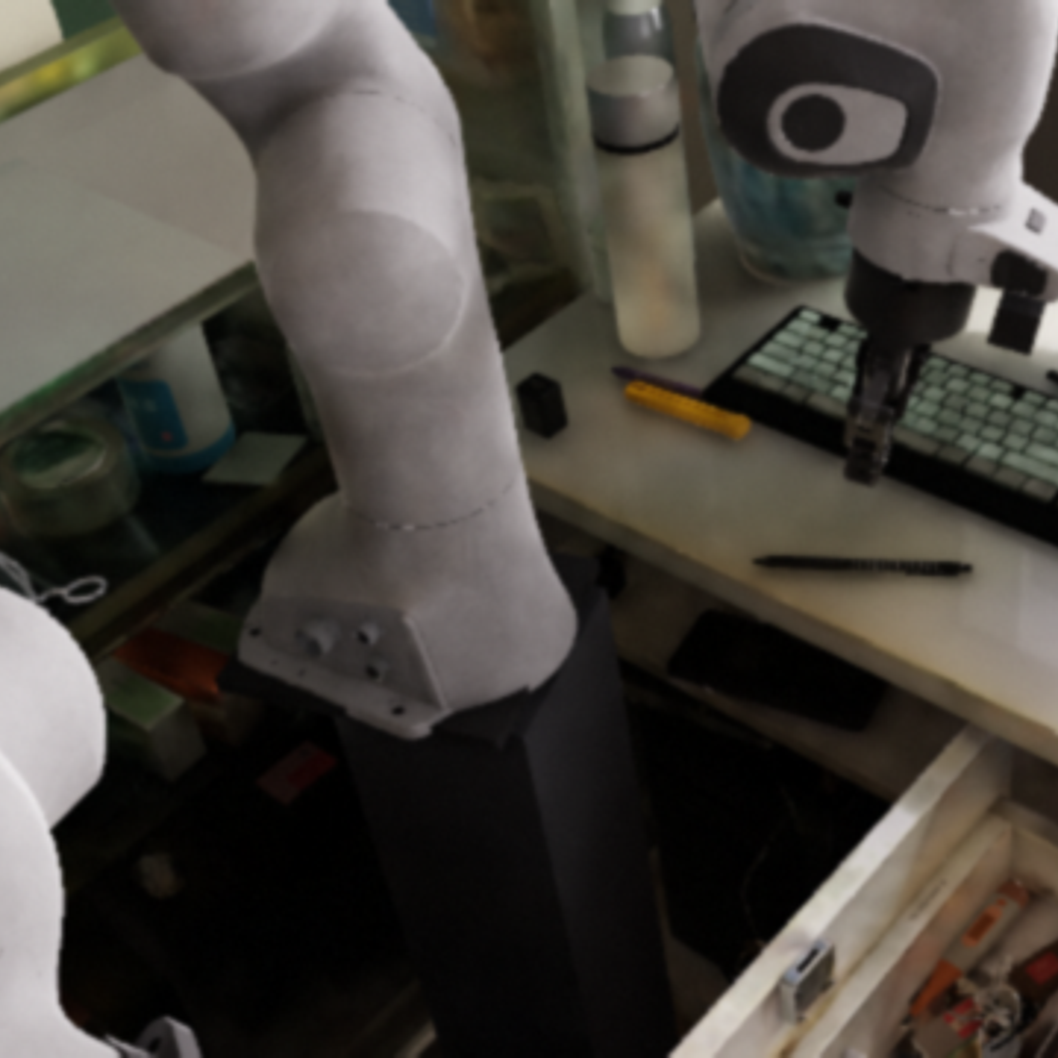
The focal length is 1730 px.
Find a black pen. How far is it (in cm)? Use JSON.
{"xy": [909, 571], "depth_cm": 113.6}
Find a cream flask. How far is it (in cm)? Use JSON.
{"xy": [653, 292], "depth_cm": 131.4}
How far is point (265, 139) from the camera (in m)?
0.90
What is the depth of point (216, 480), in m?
1.41
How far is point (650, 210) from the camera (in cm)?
126.8
